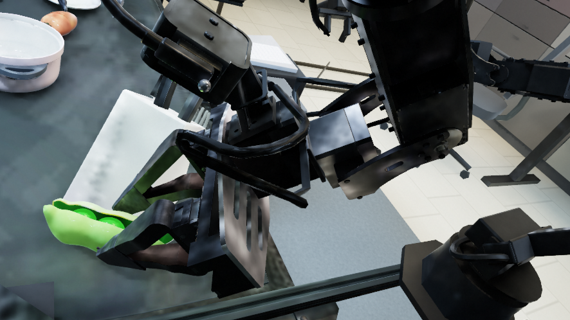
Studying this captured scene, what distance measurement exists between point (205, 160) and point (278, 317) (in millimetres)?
285

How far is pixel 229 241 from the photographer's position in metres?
0.189

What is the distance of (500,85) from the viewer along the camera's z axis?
0.430m

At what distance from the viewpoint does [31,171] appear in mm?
415

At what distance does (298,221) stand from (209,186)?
4.680ft

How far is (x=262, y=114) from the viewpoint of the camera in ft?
0.735

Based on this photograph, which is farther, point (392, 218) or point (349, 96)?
point (392, 218)

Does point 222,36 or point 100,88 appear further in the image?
point 100,88

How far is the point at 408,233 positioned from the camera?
1862 mm

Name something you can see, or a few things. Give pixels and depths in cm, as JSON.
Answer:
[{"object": "keyboard", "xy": [262, 49], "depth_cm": 150.7}, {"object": "white pot", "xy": [1, 46], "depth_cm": 53.4}]

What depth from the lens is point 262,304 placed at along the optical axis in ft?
1.271

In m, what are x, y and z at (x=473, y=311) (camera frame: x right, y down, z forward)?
(0.205, 0.165, 0.432)

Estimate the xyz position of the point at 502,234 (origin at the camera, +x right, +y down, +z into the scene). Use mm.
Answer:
(224, 77, 410)

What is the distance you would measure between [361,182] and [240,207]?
7.4 centimetres

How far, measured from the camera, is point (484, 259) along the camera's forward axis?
38.5 cm

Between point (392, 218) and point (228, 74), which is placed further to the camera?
point (392, 218)

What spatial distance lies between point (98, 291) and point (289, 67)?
1.239 meters

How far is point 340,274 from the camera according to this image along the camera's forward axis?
1506 mm
